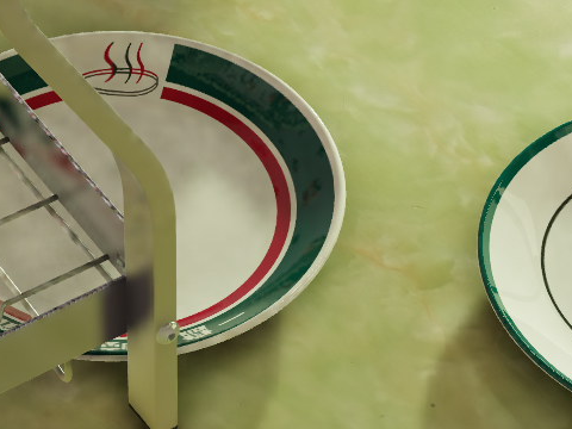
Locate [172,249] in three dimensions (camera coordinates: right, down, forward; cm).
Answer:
(-3.9, 1.2, 88.2)

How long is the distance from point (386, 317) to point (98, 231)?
0.399ft

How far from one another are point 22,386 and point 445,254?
0.18m

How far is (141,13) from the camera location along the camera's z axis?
111.5cm

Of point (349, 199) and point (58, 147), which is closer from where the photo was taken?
point (58, 147)

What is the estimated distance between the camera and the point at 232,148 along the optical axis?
41.27 inches

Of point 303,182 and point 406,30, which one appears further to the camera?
point 406,30

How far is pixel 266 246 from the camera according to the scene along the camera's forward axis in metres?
1.01

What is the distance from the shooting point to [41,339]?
901mm

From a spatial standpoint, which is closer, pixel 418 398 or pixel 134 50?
pixel 418 398

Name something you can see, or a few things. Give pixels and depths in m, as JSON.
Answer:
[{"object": "silver dish rack", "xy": [135, 238], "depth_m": 0.886}]

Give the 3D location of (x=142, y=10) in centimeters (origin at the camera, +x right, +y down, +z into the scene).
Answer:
(-6.2, -8.9, 111.6)

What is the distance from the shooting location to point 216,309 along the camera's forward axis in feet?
3.22

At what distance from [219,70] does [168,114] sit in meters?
0.03

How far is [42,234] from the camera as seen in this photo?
1.01 metres

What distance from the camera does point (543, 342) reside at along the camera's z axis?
0.97m

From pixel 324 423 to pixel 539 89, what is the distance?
0.680 feet

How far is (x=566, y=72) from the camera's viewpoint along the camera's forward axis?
1099 mm
